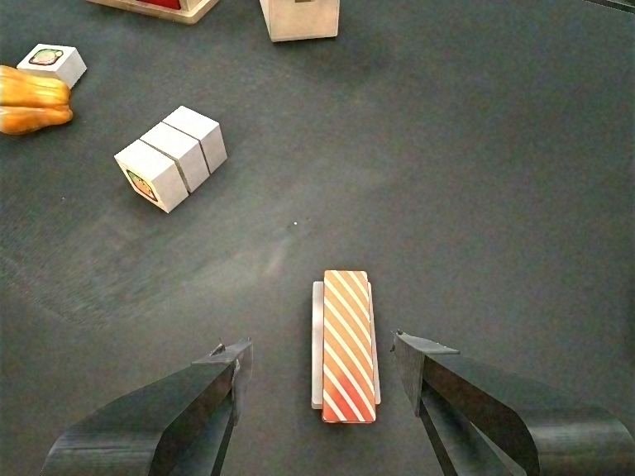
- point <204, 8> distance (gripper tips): 42.2 cm
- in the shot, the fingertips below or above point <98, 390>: above
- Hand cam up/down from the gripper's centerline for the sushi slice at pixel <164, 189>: up
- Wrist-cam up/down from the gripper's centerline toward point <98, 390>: down
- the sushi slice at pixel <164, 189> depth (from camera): 24.7 cm
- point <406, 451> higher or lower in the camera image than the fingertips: lower
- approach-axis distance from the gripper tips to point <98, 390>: 4.4 cm
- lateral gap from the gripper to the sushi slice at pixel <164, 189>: 10.3 cm to the left
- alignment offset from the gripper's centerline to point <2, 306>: 19.6 cm to the left, 2.8 cm down
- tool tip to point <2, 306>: 21.4 cm
